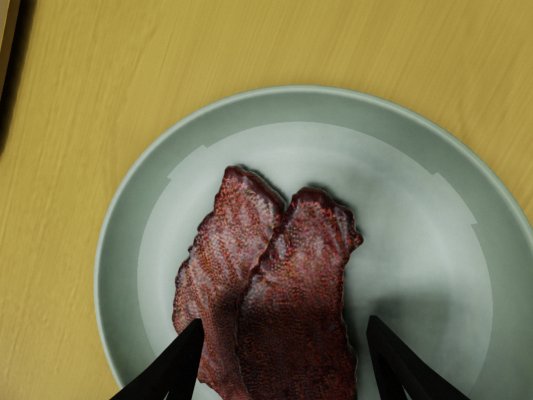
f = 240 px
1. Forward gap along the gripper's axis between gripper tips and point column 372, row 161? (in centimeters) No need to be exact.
4 cm more.
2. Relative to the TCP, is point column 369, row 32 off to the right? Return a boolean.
True
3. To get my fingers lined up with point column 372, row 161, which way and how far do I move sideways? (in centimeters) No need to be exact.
From here, 4 cm to the right.
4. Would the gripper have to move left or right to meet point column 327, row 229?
That's right.
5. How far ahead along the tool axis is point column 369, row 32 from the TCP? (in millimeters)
67 mm from the fingertips.
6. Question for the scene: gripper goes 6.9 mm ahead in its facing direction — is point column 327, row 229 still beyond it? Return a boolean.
True
